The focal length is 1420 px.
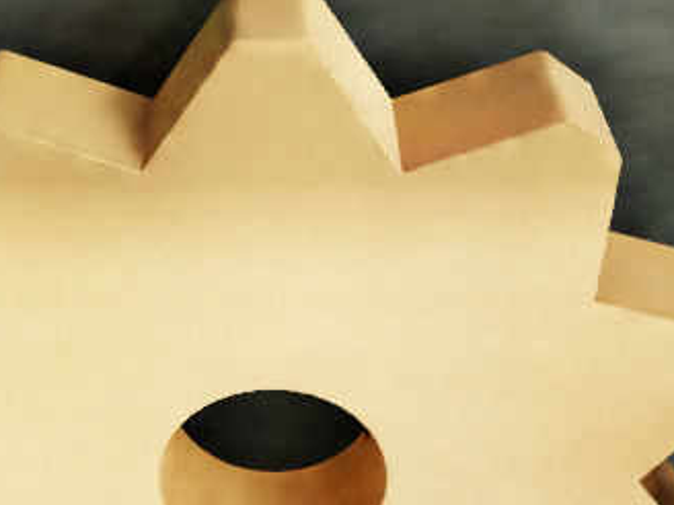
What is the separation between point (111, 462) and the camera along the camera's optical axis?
0.079m

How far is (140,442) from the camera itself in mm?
78

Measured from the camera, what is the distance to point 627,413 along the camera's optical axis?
0.078m

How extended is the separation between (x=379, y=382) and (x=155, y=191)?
0.054 ft

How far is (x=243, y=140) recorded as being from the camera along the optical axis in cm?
6.8

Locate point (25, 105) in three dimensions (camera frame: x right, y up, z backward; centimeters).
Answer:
(-1.6, 0.7, -7.1)

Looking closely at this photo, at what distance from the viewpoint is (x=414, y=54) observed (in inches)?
3.32

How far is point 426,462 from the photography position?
0.079m

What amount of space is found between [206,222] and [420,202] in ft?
0.035

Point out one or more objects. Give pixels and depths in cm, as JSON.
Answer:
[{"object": "orange gear", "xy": [288, 216], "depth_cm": 7.1}]

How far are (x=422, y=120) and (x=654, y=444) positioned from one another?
23mm

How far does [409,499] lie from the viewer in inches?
3.18

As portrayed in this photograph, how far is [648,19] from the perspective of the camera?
0.083 meters

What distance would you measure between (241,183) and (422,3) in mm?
20

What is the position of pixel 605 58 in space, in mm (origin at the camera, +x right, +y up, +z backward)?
(16, 11, -85)
